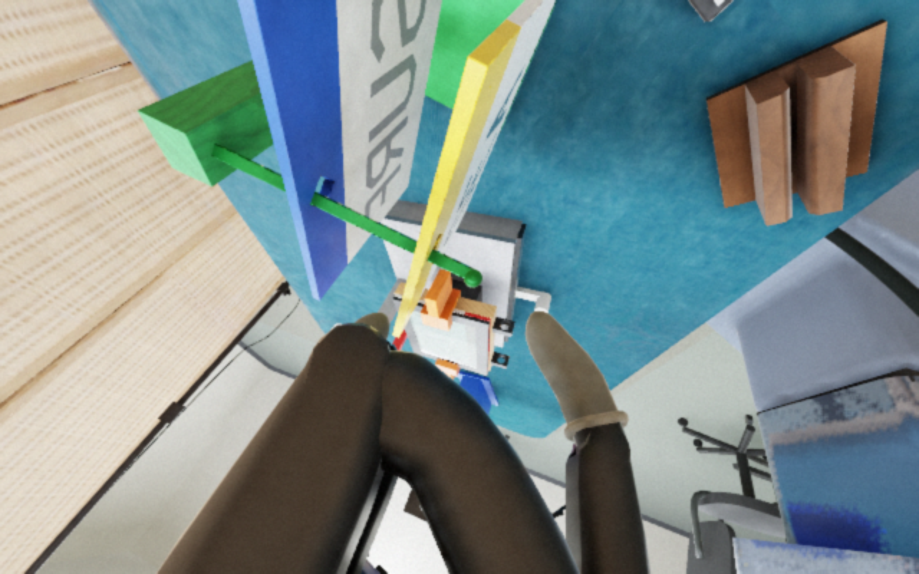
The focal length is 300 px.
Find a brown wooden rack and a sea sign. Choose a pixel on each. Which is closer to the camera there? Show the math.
Brown wooden rack: pixel (804, 145), depth: about 18.0 cm
Sea sign: pixel (450, 178), depth: about 7.2 cm
Compare the depths: 7.2 < 18.0
Answer: sea sign
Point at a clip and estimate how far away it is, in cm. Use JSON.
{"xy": [434, 306], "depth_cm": 28.3}
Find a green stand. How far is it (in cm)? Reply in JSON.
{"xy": [224, 125], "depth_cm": 10.5}
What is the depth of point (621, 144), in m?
0.234
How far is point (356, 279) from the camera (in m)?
0.545
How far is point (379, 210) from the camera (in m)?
0.183
